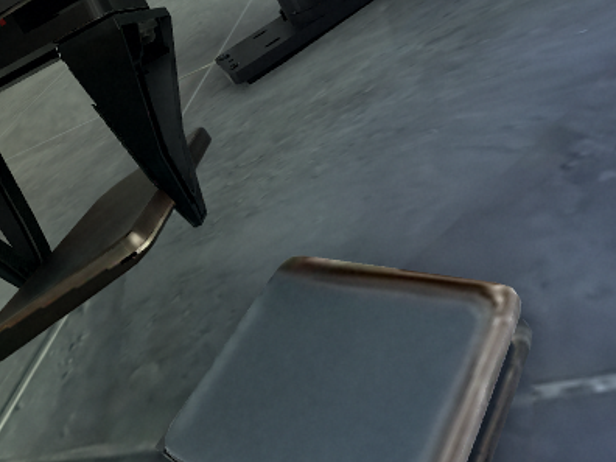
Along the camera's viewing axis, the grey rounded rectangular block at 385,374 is 174 millimeters out.
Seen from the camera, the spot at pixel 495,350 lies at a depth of 161 millimeters.
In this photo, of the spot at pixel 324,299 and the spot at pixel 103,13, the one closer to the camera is the spot at pixel 103,13.
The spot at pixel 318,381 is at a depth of 185 millimeters.
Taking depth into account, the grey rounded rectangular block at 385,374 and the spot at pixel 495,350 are 34 millimeters apart.
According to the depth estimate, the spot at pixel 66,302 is 181 millimeters from the camera.
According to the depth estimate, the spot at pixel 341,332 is 195 millimeters from the camera.
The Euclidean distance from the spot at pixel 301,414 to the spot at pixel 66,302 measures 79 millimeters.
